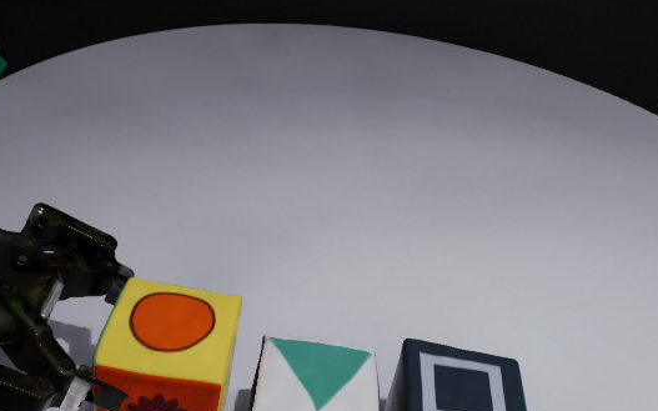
Q: Tell me how far it is between point (428,335) and point (466,86).
[A] 1020 mm
[B] 509 mm
A: B
Q: Tell which is farther away: the cube toy at pixel (302,382) or point (498,175).
[A] the cube toy at pixel (302,382)
[B] point (498,175)
A: B
Q: Report the depth value at point (428,335).
[A] 329 mm
[B] 1209 mm
[C] 631 mm
A: C
Q: What depth does the camera see point (563,387) at?
[A] 321 mm
[B] 605 mm
A: B
Q: What's the 3D distance point (498,175) to the cube toy at pixel (302,382)?
[A] 976 mm
[B] 113 mm
[C] 232 mm
[D] 476 mm
A: D
Q: When you look at this picture and think about how far things are from the camera, which would you say is nearer, point (240,397) or point (9,4)?
[A] point (240,397)
[B] point (9,4)
A: A
Q: What distance is point (466,86) from the camera at?
[A] 1910 mm
[B] 1051 mm
A: B
